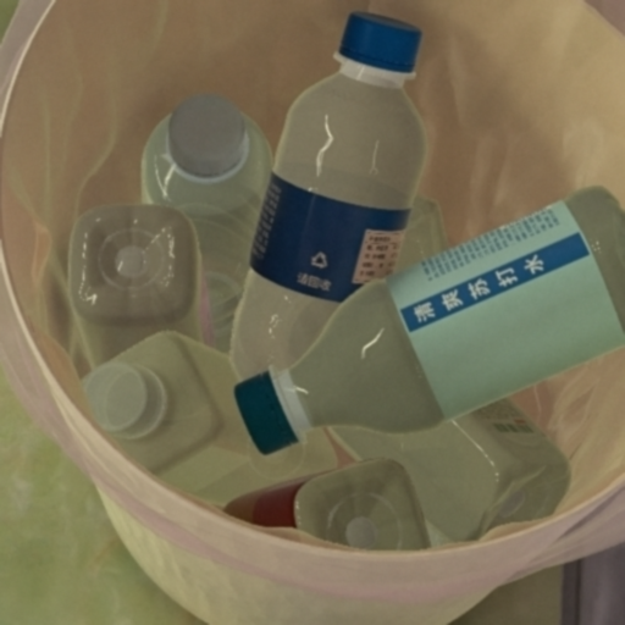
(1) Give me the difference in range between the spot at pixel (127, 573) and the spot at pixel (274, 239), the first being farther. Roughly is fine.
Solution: 5 inches
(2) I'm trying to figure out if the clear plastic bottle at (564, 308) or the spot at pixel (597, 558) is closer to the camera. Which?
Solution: the clear plastic bottle at (564, 308)
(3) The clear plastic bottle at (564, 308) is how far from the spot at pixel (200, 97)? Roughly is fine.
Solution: 7 inches
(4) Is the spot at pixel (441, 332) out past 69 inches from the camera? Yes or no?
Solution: no
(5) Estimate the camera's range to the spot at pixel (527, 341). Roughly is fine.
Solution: 29 inches
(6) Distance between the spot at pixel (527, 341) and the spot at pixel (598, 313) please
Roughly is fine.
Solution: 1 inch
